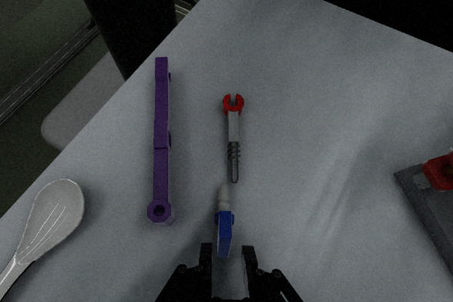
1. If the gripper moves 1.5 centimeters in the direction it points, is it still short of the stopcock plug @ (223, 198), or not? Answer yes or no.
yes
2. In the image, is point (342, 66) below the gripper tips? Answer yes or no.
no
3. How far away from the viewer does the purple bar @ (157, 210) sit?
about 19.0 centimeters
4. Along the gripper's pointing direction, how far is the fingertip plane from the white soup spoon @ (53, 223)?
about 2.8 centimeters
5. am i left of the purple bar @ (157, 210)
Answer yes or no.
no
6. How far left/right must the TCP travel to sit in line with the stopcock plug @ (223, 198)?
0.2 centimeters to the left
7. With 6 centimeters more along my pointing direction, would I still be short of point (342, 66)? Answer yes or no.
yes
